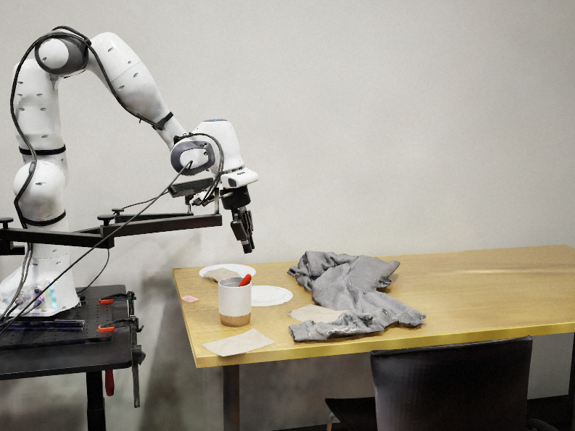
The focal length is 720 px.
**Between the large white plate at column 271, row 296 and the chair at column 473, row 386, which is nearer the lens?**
the chair

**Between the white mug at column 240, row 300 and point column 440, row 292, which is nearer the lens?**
the white mug at column 240, row 300

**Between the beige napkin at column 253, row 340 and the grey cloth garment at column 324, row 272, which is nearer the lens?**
the beige napkin

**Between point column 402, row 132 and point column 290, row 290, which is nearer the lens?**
point column 290, row 290

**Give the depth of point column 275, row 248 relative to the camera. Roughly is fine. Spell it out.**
two hundred fifty-six centimetres

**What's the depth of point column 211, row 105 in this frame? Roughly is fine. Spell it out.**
two hundred forty-one centimetres

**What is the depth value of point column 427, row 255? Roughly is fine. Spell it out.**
two hundred sixty-two centimetres

